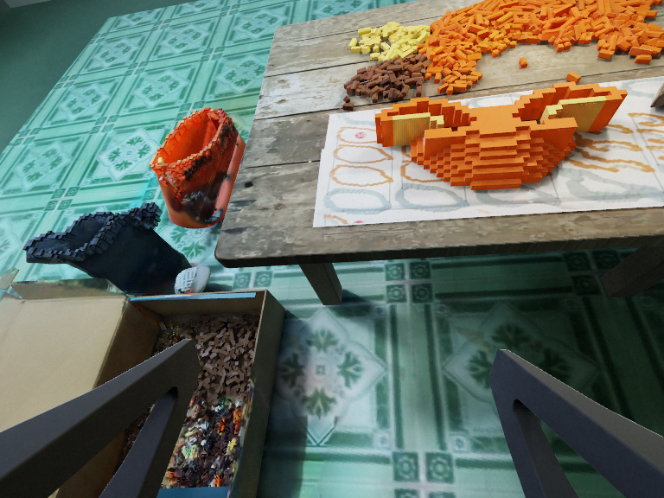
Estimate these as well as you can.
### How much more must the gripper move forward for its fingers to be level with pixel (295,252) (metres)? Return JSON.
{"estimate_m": 0.235}

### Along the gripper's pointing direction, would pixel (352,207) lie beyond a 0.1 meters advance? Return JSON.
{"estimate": true}

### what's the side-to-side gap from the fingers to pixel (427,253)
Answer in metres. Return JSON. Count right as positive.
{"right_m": 0.088}

